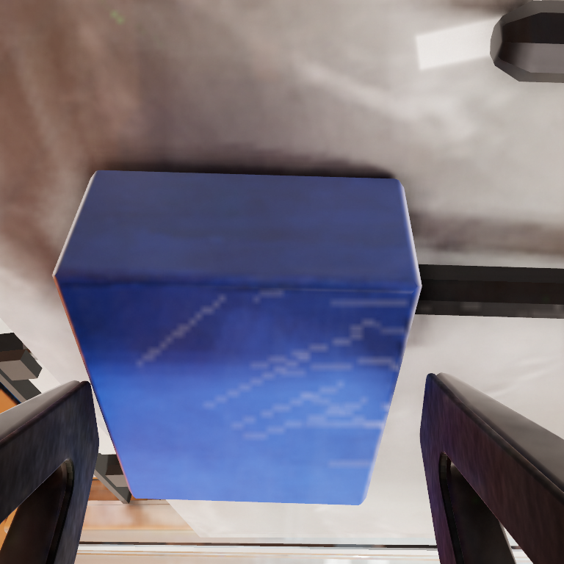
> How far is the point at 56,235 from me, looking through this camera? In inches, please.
4.1 inches.
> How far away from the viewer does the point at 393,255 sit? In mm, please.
75 millimeters.
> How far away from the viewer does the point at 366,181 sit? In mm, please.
85 millimeters.
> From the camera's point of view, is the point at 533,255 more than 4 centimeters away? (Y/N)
Y.
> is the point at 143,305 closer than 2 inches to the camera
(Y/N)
N.
